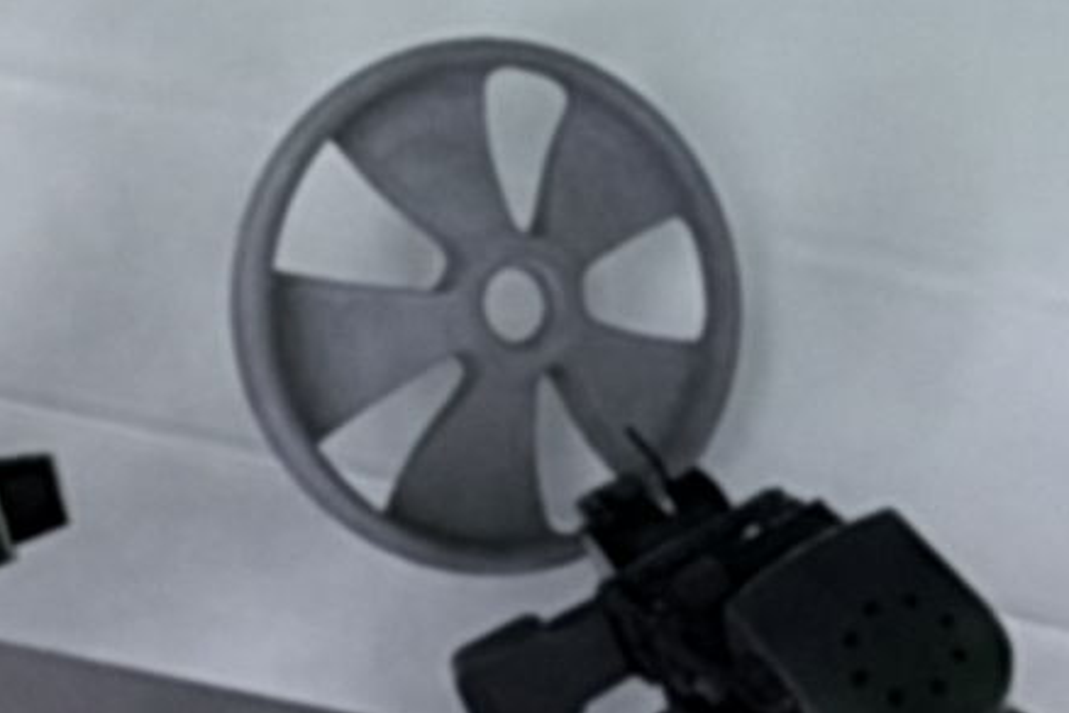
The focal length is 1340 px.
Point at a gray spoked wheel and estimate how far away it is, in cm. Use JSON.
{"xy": [399, 145], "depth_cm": 72.5}
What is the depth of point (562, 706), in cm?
60.2
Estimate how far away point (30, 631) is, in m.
0.825
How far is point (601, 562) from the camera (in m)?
0.663
